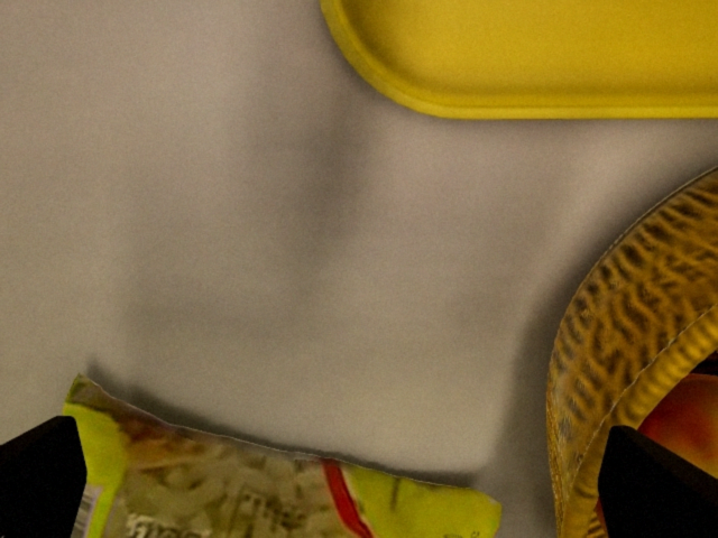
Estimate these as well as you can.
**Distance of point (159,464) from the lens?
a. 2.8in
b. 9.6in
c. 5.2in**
b. 9.6in

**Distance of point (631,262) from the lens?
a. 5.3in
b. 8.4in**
b. 8.4in

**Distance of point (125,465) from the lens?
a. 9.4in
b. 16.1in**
a. 9.4in

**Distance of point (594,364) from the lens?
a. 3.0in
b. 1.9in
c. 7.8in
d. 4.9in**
c. 7.8in

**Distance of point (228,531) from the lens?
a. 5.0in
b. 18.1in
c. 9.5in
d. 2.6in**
c. 9.5in

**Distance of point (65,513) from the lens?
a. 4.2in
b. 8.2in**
a. 4.2in

